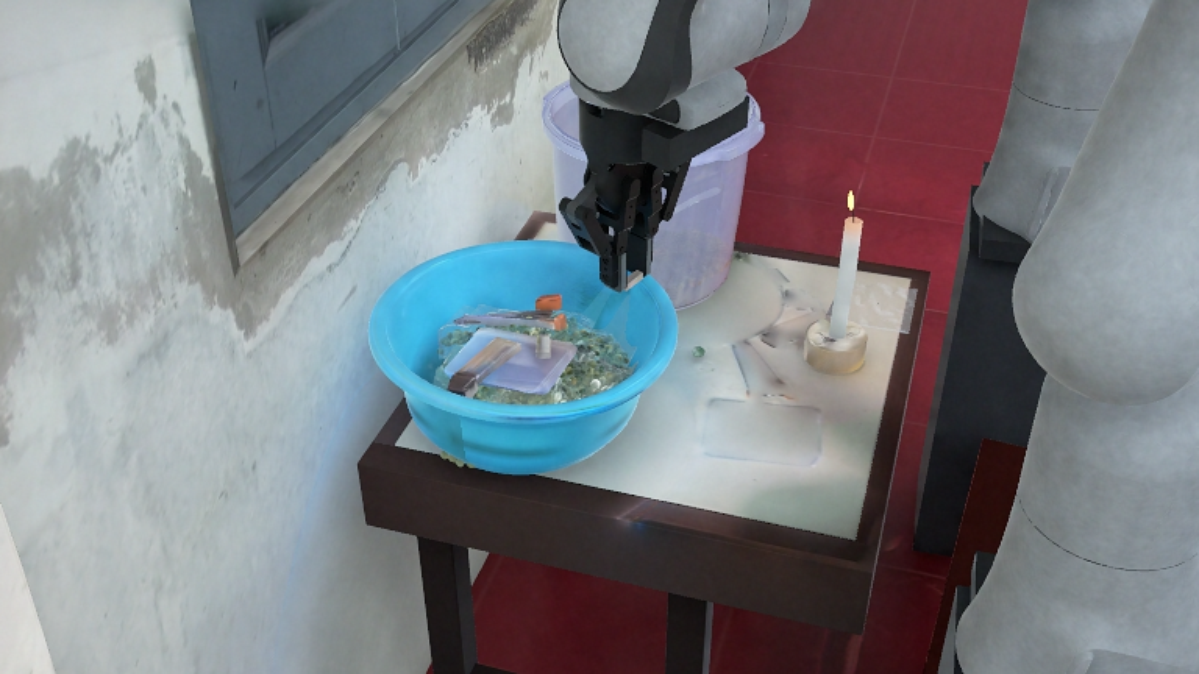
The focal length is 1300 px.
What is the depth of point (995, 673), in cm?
83.2
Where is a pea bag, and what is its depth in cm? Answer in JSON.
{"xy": [600, 342], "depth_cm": 109.9}
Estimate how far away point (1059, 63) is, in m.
1.218
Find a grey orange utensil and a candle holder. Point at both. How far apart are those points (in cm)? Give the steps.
Grey orange utensil: pixel (544, 322), depth ≈ 109.2 cm
Candle holder: pixel (836, 342), depth ≈ 115.5 cm
Gap in the image plane ≈ 25.7 cm
Depth gap = 115.5 − 109.2 = 6.3 cm
Distance = √(gap in the image plane² + depth gap²) = √(25.7² + 6.3²) = 26.5 cm
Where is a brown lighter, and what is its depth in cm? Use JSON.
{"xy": [469, 383], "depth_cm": 100.5}
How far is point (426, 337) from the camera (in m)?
1.128
